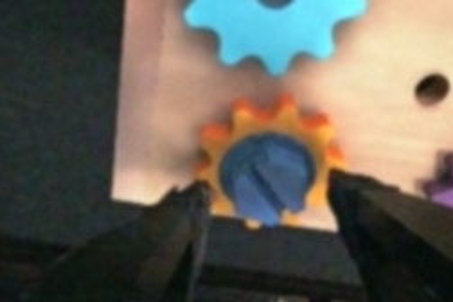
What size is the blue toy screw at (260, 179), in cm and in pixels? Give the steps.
True size ≈ 3.4 cm
Endpoints: (226, 197), (312, 154)
Size in the image = √((312 − 226)² + (197 − 154)²) = 96 px
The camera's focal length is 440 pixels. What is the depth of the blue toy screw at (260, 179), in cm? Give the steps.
Depth = focal length × true size / size in the image = 440 × 3.4 / 96 = 15.6 cm
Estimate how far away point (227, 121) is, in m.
0.151
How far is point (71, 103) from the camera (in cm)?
28.3
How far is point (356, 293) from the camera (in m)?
0.398
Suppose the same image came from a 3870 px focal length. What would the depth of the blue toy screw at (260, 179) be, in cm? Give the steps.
Depth = focal length × true size / size in the image = 3870 × 3.4 / 96 = 137.1 cm
